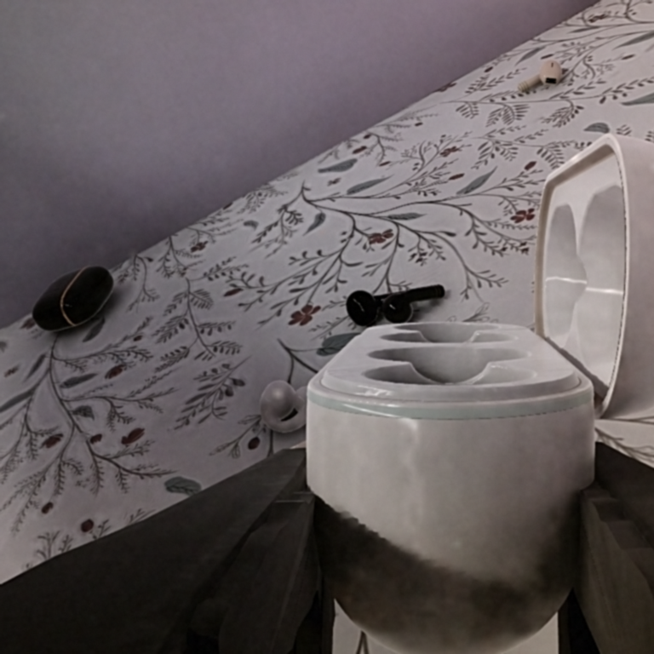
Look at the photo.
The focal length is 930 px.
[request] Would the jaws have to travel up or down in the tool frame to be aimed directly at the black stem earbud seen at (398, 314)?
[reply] down
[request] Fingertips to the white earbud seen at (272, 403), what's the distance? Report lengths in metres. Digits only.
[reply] 0.317
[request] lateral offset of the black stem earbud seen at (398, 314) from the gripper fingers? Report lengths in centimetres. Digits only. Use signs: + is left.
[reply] 1.8
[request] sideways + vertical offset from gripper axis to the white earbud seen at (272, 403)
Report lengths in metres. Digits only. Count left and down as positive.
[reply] (0.072, 0.135)
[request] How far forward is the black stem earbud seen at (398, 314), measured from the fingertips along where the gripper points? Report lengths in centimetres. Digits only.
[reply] 32.3
